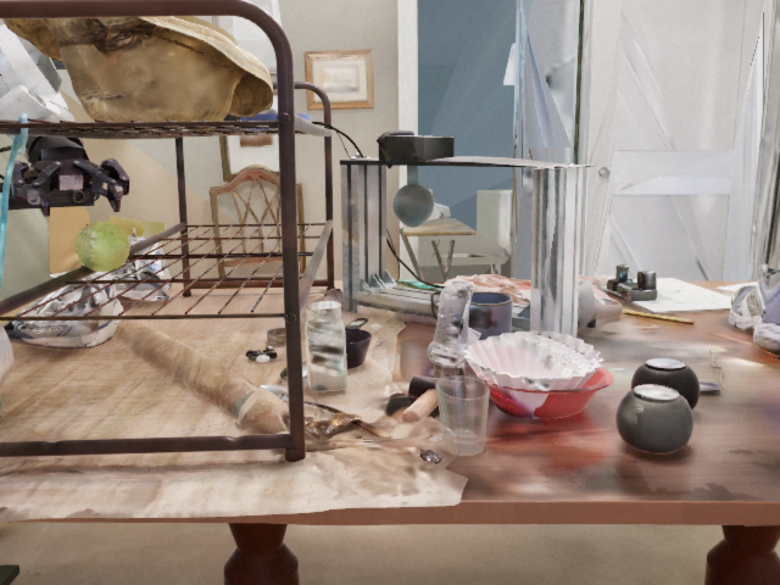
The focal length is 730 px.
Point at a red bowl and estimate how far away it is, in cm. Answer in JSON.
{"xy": [558, 399], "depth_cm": 74.9}
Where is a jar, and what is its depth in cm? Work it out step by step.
Position in the image: (322, 378)
Edge pixels: (323, 301), (328, 391)
Size in pixels = sqrt((328 - 323)^2 + (391 - 301)^2) = 90 px
Actual size: about 10.7 cm
Distance = focal length * actual size / size in pixels = 730 * 10.7 / 90 = 86.8 cm
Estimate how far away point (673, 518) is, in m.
0.596
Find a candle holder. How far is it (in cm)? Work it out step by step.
Position in the image: (673, 424)
Edge pixels: (651, 453), (656, 403)
Size in pixels = sqrt((656 - 651)^2 + (453 - 403)^2) = 50 px
Actual size: about 4.7 cm
Distance = focal length * actual size / size in pixels = 730 * 4.7 / 50 = 68.6 cm
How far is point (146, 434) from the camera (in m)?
0.745
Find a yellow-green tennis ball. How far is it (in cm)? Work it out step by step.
Position in the image: (100, 255)
Edge pixels: (78, 234), (126, 258)
Size in pixels = sqrt((126 - 78)^2 + (258 - 234)^2) = 54 px
Actual size: about 6.3 cm
Distance = focal length * actual size / size in pixels = 730 * 6.3 / 54 = 85.2 cm
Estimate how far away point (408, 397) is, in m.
0.836
